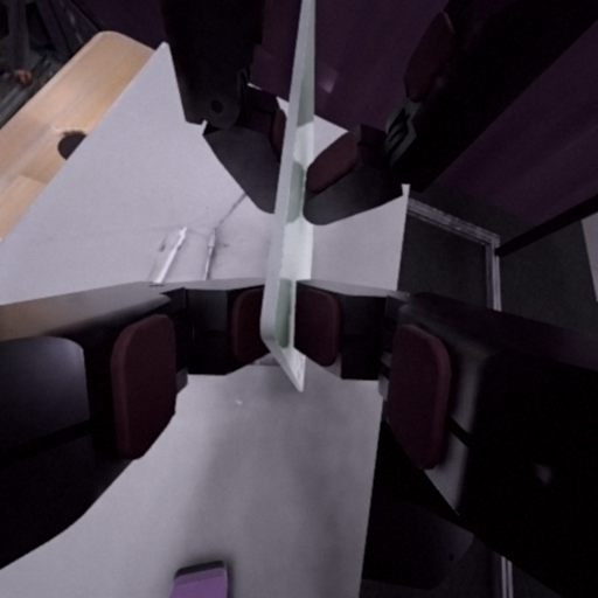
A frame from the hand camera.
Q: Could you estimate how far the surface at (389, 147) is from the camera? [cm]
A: 13.6cm
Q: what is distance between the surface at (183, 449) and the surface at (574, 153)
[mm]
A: 1934mm
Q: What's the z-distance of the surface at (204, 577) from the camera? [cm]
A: 25.4cm
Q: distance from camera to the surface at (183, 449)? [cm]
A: 30.4cm
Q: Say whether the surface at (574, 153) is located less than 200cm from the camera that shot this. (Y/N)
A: Y
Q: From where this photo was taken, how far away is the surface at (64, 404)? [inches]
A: 1.8in
